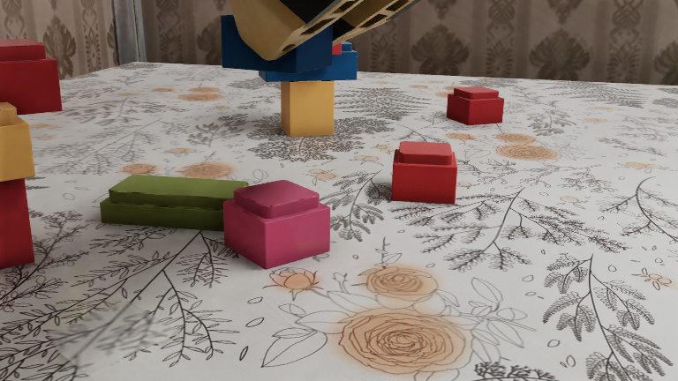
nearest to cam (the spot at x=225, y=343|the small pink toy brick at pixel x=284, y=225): The spot at x=225, y=343.
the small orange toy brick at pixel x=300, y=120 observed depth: 475 millimetres.
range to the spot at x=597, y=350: 211 millimetres.
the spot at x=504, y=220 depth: 322 millimetres.
